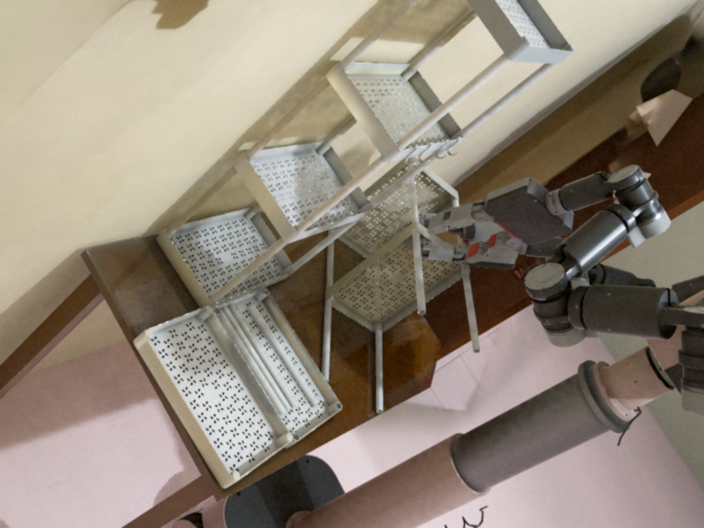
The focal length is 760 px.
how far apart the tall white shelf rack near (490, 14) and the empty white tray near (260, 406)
0.87 m.
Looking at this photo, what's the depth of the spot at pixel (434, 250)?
1.74 m.
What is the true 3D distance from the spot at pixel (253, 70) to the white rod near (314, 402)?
0.76 m.
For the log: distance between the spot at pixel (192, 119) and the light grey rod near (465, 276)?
0.82 m.
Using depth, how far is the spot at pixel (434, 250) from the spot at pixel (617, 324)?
0.60 m.
